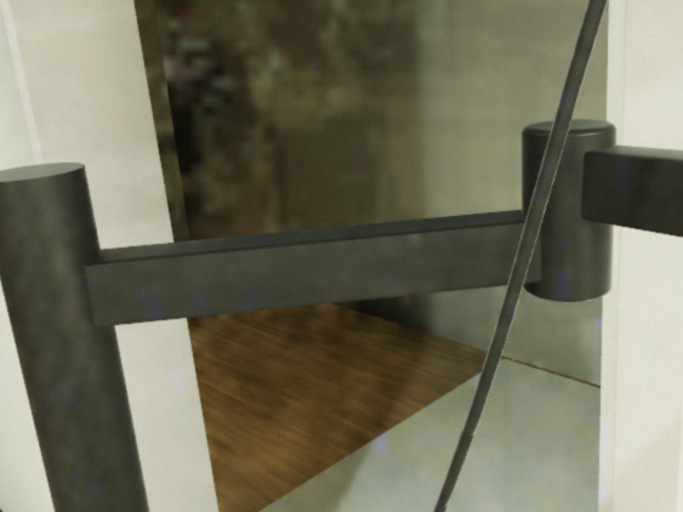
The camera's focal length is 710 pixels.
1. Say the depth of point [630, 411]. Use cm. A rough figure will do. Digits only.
44
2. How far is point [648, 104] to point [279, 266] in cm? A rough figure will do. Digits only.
24
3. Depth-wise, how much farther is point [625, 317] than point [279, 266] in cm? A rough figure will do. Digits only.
17
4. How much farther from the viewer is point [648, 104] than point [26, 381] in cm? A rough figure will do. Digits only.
12
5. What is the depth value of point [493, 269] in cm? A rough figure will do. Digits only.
26
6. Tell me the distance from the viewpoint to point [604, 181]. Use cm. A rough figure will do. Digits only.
24
